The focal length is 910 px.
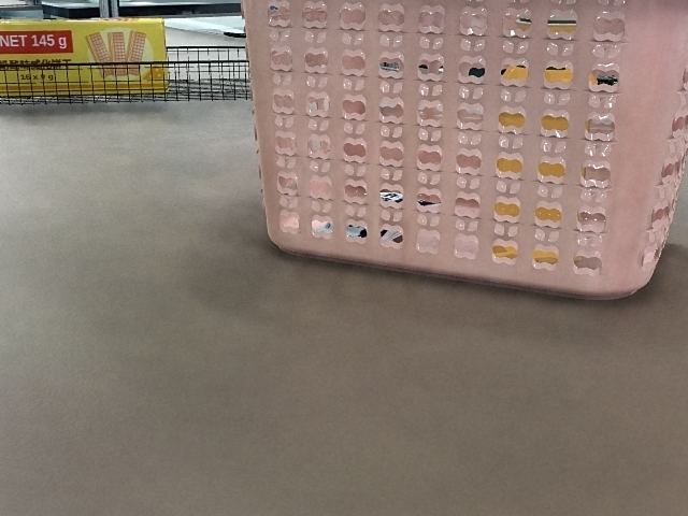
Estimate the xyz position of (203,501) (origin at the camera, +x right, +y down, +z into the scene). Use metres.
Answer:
(-0.048, 0.084, 0.313)

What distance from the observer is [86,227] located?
616 millimetres

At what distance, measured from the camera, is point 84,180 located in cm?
74.0

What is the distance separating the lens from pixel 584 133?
456 mm

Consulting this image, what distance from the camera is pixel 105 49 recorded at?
3.353 ft

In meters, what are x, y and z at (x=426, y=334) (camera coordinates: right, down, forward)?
(0.040, 0.038, 0.449)

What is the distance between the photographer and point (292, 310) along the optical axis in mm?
479

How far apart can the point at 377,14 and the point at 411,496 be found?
10.41 inches

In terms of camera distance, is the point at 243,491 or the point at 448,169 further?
the point at 448,169

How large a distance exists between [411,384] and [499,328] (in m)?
0.079

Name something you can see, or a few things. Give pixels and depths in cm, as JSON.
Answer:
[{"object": "pink basket", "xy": [653, 143], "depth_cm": 45.7}]

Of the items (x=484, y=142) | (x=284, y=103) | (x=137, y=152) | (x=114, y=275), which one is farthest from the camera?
(x=137, y=152)

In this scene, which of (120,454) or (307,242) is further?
(307,242)

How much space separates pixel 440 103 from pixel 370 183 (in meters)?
0.063

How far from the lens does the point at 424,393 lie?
1.279 feet

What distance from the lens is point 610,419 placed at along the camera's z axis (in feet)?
1.213

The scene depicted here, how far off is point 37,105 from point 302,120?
2.170ft

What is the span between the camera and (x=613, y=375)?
1.338ft
